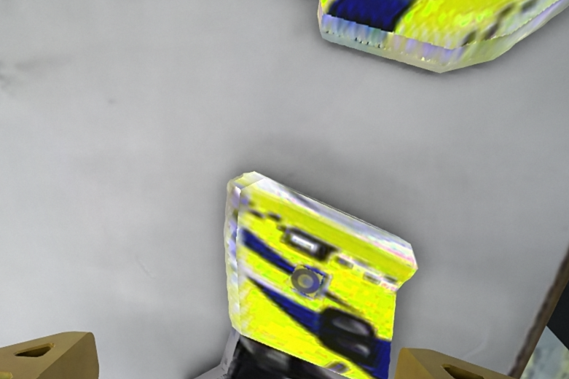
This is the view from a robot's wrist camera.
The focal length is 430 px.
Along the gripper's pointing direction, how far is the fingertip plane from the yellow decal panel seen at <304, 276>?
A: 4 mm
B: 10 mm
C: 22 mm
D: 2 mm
C
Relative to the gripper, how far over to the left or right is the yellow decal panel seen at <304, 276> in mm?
15 mm right.
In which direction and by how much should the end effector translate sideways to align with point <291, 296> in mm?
12 mm right.
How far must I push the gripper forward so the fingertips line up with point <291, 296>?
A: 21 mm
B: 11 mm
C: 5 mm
A
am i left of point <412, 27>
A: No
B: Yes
B
